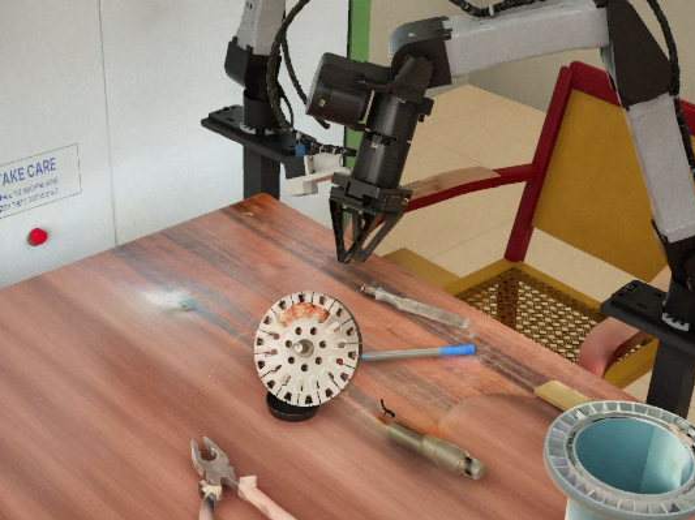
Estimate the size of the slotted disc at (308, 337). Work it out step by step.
Real size ~ 12.8 cm
Opposite edges: (308, 291), (308, 406)
Size in the image = 406 - 291 = 115 px
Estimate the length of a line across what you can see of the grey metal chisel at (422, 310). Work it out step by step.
Real size ~ 15.5 cm
Opposite edges: (361, 289), (468, 327)
Size in the image = sqrt((468 - 361)**2 + (327 - 289)**2) = 114 px
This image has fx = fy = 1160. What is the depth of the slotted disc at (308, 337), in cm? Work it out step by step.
Distance from the camera = focal length * real size / size in the image = 1160 * 12.8 / 115 = 129.1 cm
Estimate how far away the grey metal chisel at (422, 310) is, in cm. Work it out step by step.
Distance from the camera = focal length * real size / size in the image = 1160 * 15.5 / 114 = 157.7 cm
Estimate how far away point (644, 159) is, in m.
1.365
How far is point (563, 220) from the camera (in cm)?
214.1
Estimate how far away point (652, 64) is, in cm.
128.1
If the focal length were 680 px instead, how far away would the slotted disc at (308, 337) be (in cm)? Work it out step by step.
Distance from the camera = focal length * real size / size in the image = 680 * 12.8 / 115 = 75.7 cm
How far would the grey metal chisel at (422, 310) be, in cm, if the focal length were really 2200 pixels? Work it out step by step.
Distance from the camera = focal length * real size / size in the image = 2200 * 15.5 / 114 = 299.1 cm
